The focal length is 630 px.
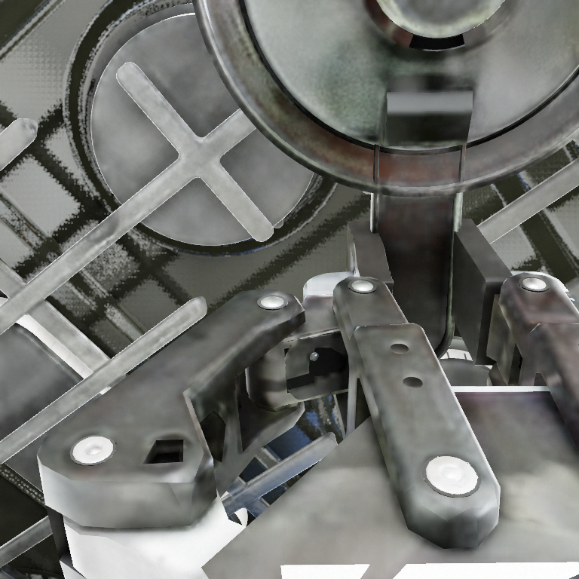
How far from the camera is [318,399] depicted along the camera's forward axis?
0.38 meters

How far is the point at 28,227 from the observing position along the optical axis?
1.076 feet

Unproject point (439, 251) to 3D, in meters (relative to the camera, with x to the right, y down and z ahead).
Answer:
(0.039, -0.010, 0.162)

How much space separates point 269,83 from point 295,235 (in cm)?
19.3

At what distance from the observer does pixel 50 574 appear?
0.44m

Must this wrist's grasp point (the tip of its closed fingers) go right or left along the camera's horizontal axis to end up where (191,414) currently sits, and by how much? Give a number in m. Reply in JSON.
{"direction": "left", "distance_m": 0.046}

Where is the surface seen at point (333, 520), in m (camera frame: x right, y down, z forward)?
(0.005, 0.028, 0.077)

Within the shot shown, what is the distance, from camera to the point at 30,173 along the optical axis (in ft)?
1.04

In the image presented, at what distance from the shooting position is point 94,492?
81 mm

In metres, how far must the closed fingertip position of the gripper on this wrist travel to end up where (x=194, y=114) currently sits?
0.15

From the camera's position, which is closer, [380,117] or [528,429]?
[528,429]

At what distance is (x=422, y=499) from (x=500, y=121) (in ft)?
0.35

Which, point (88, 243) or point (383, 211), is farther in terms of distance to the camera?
point (88, 243)

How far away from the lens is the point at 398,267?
16.4 centimetres

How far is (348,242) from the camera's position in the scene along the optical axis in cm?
16.5

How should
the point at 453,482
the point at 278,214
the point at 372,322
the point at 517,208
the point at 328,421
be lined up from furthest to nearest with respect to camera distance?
1. the point at 328,421
2. the point at 278,214
3. the point at 517,208
4. the point at 372,322
5. the point at 453,482

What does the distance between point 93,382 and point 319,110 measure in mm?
201

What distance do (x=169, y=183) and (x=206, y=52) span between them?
6.1cm

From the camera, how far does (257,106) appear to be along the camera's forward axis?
0.15m

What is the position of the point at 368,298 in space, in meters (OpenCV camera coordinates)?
(0.015, 0.002, 0.122)

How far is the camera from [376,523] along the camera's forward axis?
7.6 centimetres

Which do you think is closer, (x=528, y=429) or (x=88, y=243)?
(x=528, y=429)

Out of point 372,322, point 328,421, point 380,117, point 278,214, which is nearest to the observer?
point 372,322

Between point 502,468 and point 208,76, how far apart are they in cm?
23.1

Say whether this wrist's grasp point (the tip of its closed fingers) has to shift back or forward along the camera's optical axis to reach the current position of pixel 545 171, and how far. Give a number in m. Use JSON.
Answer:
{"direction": "forward", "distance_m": 0.133}

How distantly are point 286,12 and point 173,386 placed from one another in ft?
0.28

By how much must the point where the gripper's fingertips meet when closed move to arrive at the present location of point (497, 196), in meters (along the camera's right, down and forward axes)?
(0.077, -0.039, 0.156)
